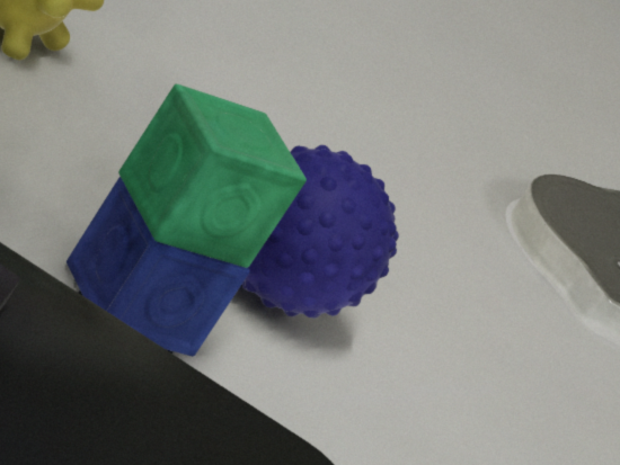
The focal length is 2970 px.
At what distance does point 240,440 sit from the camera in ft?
3.67

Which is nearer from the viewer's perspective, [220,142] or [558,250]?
[220,142]

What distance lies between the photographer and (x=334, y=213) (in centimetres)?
143.7

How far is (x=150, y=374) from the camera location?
112.1 cm

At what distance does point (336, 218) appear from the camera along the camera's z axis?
4.715 feet

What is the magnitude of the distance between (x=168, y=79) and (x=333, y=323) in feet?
0.71

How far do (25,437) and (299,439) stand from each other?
5.73 inches

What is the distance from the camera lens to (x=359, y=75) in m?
1.83

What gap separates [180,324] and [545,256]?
404mm

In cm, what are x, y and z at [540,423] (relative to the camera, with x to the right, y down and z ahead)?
(12.0, 10.0, 155.0)

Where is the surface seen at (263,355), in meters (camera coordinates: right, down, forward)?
(-0.023, 0.059, 1.435)

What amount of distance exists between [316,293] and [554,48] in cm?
68.5

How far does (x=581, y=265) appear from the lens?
5.610ft

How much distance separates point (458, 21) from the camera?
6.637ft

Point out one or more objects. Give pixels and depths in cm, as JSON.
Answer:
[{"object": "green cube", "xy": [229, 172], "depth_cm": 133.1}]

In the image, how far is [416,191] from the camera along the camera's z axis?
67.80 inches

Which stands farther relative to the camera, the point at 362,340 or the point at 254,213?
the point at 362,340
